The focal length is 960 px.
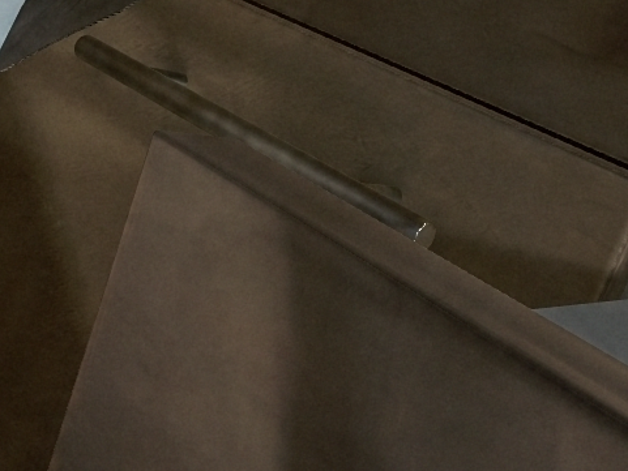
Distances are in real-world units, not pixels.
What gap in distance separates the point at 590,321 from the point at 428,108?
0.505ft

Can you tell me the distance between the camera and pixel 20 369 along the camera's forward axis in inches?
20.33

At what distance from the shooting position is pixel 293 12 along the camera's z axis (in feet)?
1.285

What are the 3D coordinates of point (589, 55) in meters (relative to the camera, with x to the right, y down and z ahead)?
(0.090, -0.059, 0.306)

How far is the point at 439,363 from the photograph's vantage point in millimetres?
109

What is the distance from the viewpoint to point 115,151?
467mm

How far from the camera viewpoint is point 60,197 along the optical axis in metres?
0.496

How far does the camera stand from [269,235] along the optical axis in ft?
0.416

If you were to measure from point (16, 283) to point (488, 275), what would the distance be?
29.0cm

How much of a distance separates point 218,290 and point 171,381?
0.054ft

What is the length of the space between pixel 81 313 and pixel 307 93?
0.176 m

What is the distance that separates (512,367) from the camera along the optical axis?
10.3 centimetres

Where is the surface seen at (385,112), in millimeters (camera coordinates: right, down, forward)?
(27, -47, 361)

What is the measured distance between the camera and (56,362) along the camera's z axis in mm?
495

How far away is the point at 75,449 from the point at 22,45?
247 millimetres

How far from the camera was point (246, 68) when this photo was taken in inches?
16.12

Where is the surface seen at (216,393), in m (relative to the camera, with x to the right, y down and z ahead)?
(-0.013, 0.021, 0.133)
